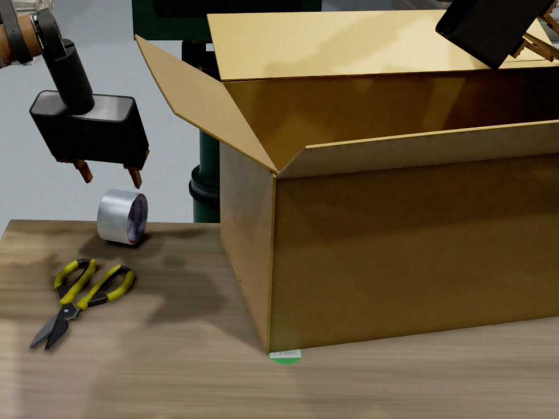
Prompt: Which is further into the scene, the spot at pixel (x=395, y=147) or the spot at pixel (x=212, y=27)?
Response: The spot at pixel (x=212, y=27)

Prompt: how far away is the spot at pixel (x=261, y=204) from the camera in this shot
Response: Approximately 1.017 metres

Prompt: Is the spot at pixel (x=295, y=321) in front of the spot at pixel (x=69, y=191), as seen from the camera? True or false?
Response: True

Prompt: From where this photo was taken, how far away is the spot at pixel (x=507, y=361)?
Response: Approximately 1.088 metres

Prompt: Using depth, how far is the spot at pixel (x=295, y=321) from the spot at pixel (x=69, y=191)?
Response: Approximately 2.133 metres

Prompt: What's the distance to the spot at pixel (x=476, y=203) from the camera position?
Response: Approximately 1.042 metres

